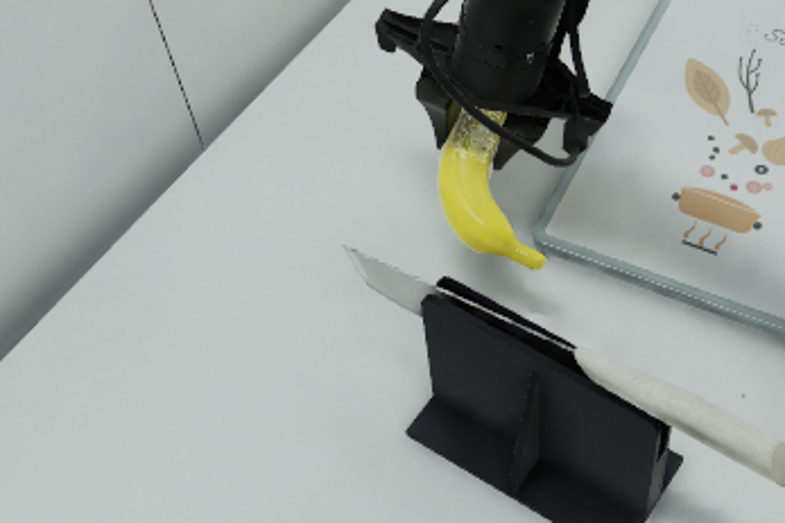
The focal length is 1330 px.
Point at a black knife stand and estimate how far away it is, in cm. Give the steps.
Location: (510, 401)
Edges: (430, 366), (658, 502)
Apparent size = √((658 − 430)² + (502 − 366)²) = 265 px
Physical size ≈ 16.2 cm
Distance from the camera = focal length × physical size ÷ apparent size = 1330 × 16.2 ÷ 265 = 81.3 cm
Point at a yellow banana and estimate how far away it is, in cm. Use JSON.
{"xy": [485, 223], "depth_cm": 84.8}
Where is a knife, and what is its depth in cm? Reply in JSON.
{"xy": [770, 465], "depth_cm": 68.0}
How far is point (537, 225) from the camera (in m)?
0.935
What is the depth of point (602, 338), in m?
0.893
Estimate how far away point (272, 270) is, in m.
0.919
